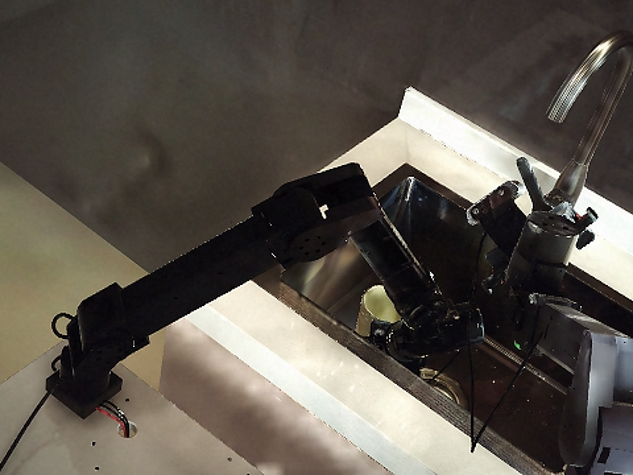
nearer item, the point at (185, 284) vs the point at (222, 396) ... the point at (185, 284)
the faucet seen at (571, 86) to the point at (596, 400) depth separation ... 0.4 metres
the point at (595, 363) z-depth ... 0.9 metres
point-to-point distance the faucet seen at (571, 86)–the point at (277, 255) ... 0.4 metres
